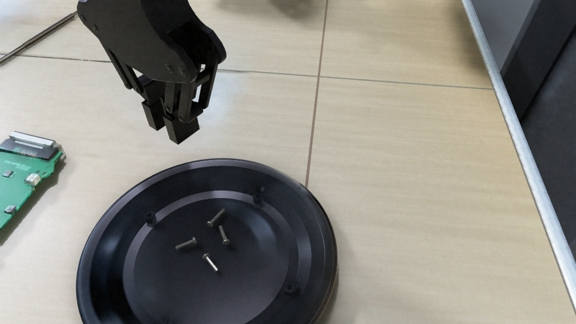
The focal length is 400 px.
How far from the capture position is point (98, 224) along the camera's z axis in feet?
0.825

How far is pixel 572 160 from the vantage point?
494 millimetres

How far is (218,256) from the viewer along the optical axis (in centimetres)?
24.9

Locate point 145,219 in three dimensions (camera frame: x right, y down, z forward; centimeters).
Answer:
(-9.2, 3.7, 26.0)

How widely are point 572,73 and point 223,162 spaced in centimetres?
37.9

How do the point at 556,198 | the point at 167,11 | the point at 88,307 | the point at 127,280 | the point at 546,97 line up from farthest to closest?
the point at 556,198
the point at 546,97
the point at 127,280
the point at 88,307
the point at 167,11

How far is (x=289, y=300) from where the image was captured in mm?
228

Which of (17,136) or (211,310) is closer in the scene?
(211,310)

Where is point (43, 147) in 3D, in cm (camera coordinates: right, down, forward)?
(-18.3, -1.1, 30.0)

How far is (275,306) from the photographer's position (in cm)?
22.8

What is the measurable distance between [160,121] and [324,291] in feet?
0.470

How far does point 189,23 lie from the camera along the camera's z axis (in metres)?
0.192

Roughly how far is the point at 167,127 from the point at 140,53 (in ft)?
0.172

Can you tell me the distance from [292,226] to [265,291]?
46 mm

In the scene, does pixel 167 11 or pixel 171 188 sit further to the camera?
pixel 171 188

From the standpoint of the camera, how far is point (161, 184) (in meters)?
0.277

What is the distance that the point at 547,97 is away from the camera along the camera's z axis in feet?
1.501
